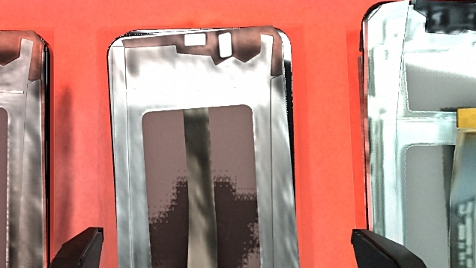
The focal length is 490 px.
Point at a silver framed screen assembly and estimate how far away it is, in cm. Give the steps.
Position in the image: (203, 220)
Endpoints: (114, 178), (291, 169)
Size in pixels = √((291 − 114)² + (178 − 169)²) = 177 px
Actual size ≈ 7.1 cm
Depth = focal length × actual size / size in pixels = 490 × 7.1 / 177 = 19.7 cm
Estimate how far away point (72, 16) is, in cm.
20.2
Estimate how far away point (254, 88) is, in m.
0.198
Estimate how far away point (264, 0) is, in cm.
20.4
